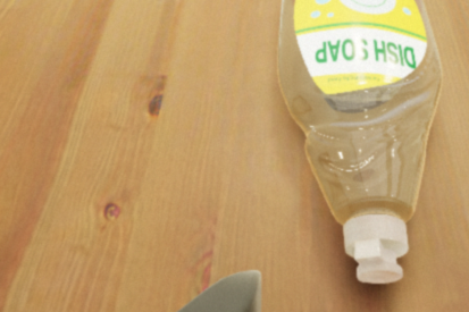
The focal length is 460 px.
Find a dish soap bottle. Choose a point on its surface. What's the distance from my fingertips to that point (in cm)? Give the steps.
Where the fingertips would meet: pixel (391, 290), depth ≈ 14.1 cm
Dish soap bottle: pixel (353, 7), depth ≈ 28.5 cm
Ahead = object depth − fingertip depth = 28.5 − 14.1 = 14.4 cm
Right of the fingertips ≈ 1.5 cm
Down from the fingertips ≈ -12.0 cm
Distance = √(ahead² + right² + down²) = √(14.4² + 1.5² + (-12.0)²) = 18.8 cm
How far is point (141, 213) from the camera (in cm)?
26.2
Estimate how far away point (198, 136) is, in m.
0.29
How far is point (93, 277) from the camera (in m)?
0.24
